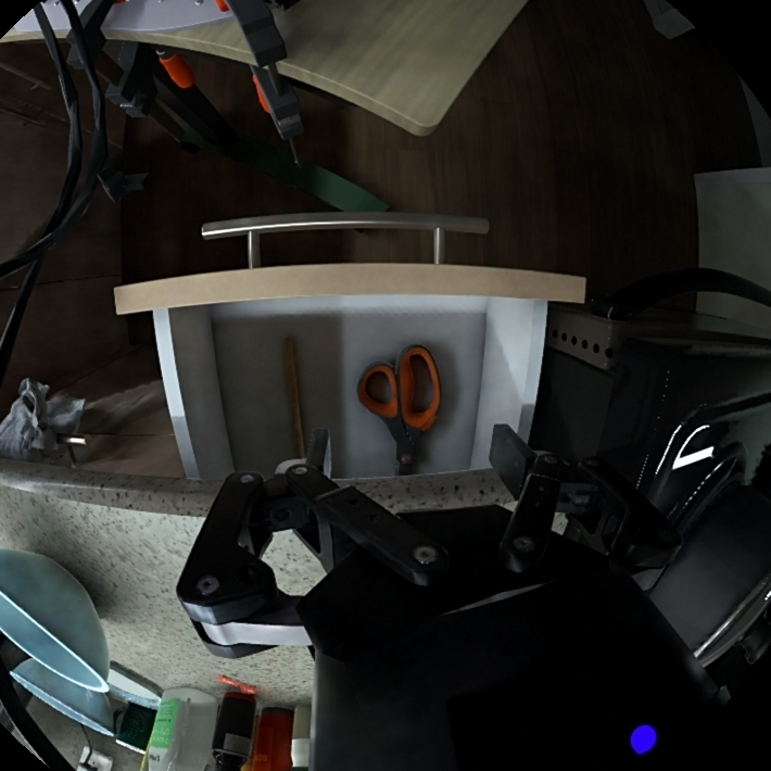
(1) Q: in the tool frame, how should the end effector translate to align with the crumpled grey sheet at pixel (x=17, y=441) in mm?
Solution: left 379, then down 49
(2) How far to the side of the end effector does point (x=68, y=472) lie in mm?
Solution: left 251
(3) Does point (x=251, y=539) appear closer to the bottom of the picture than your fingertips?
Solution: yes
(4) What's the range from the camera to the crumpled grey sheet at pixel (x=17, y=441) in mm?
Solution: 226
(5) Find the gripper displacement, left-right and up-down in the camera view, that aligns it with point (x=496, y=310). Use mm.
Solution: right 92, then up 58
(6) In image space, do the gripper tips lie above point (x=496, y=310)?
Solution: no
